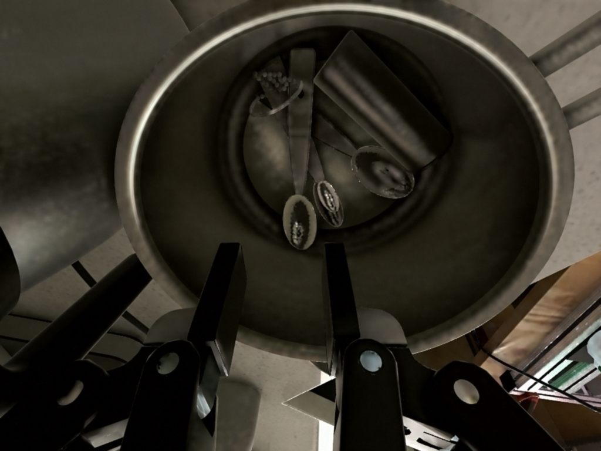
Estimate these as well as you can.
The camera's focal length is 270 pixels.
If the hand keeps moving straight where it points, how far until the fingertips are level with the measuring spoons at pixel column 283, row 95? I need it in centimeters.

11.1 cm

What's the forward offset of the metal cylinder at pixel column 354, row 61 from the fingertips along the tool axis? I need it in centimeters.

8.2 cm

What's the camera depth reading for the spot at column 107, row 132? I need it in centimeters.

10.0 cm

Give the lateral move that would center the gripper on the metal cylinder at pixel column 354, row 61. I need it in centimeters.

3.3 cm to the right

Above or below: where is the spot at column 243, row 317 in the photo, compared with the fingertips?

below

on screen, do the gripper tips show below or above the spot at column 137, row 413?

above

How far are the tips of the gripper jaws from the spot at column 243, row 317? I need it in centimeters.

8.1 cm

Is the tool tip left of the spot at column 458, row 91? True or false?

true

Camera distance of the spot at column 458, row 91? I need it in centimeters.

12.6 cm

